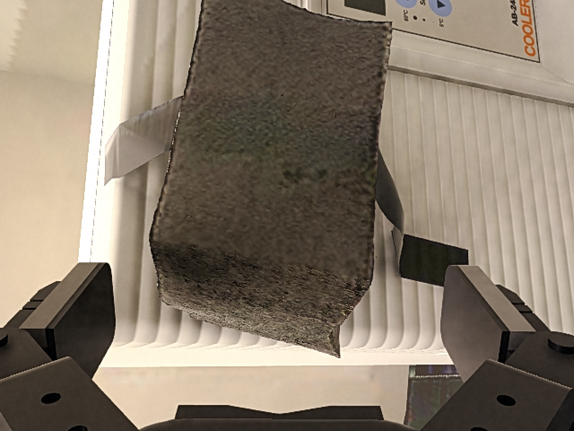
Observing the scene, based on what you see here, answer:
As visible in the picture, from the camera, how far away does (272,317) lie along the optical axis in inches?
6.68

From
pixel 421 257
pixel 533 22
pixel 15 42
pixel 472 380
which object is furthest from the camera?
pixel 15 42

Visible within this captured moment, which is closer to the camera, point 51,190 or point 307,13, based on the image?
point 307,13

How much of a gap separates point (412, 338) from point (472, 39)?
157mm

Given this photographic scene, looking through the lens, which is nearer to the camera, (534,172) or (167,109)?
(167,109)

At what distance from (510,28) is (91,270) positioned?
26.1 centimetres

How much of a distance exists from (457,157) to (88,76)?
93.7cm

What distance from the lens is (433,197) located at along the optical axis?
10.13 inches

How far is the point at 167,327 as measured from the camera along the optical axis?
0.206 m

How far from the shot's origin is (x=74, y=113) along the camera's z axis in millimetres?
1089

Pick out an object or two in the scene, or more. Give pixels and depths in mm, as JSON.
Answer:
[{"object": "dark grey foam block", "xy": [223, 252], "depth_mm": 150}]

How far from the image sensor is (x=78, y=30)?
0.830m

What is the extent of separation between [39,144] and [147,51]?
0.932 m

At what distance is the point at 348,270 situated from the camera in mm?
153

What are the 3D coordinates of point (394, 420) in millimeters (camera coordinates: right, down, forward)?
(236, 452, 1245)

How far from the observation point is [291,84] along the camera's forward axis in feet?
0.559

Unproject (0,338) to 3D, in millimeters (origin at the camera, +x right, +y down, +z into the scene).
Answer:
(-50, 21, 98)

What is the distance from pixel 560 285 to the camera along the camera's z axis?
0.270 meters
